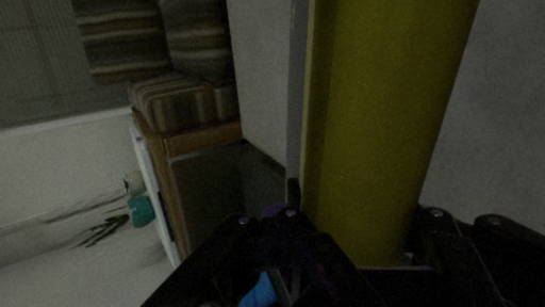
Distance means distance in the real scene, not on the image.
Please determine how far apart pixel (x=384, y=157) and pixel (x=106, y=163) are. No need to be exact.
Answer:
2.0 m
Tell me the distance from the camera to pixel (x=96, y=303). No need to be exact.
Answer:
1.4 m
When you look at this picture and think about how far things are from the camera, which would you say is nearer, pixel (x=384, y=157) or pixel (x=106, y=163)?
Answer:
pixel (x=384, y=157)
Tell me how far into the scene pixel (x=7, y=149) sits, measured from the camera. No need to be exact.
Answer:
1.5 m
What's the spatial distance between pixel (x=7, y=149) and pixel (x=178, y=67)? No need to be exact.
Answer:
1.0 m
